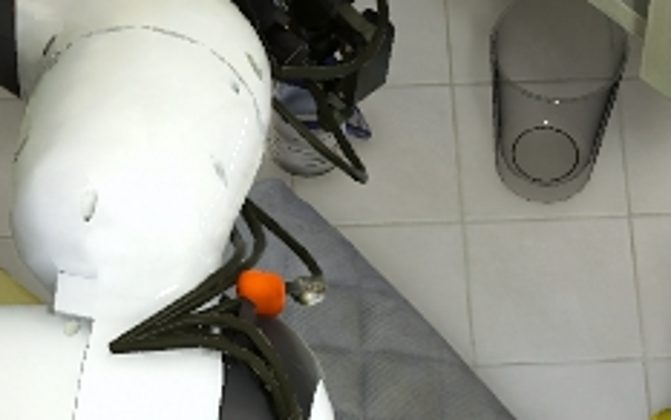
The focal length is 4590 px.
Tell me how far into the scene the clear glass container at (545, 116) sits, measured from the camera. Answer in meters.
~2.88 metres

Compute the depth of point (309, 228) in camera coordinates. Answer in meters.
~2.92 metres

Please verify whether the lens is less than 2 metres from point (560, 386).
no

In this picture, how far from the camera is point (663, 389)? Answer in meters.
~2.91 metres

Point (375, 130) — depth? Answer in meters.
~3.02 metres

Could you tell me how far apart the clear glass container at (545, 116) and point (560, 386) really are? Answer in meters.
~0.17 metres

